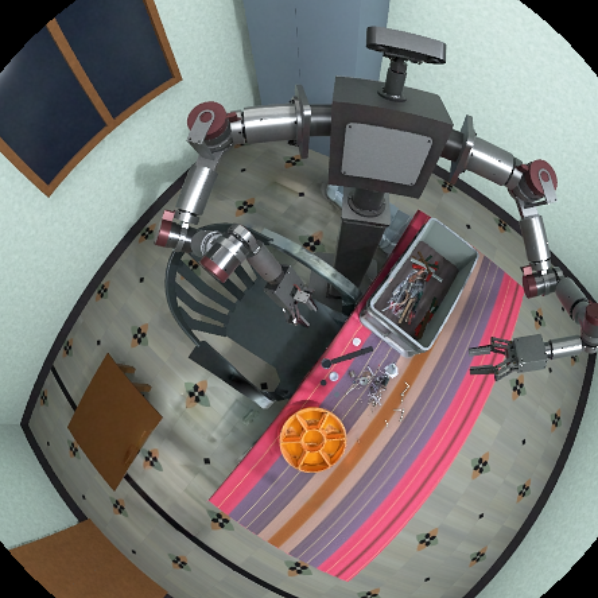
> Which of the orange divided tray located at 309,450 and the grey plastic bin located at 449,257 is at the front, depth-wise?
the orange divided tray
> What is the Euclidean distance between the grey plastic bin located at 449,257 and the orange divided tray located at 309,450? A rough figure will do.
0.9 m
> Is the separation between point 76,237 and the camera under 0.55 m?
no
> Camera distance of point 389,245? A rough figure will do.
1.6 m
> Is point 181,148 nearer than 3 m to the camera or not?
yes
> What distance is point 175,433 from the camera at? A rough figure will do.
1.4 m
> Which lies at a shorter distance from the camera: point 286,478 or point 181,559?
point 286,478
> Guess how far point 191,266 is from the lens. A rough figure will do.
1.7 m
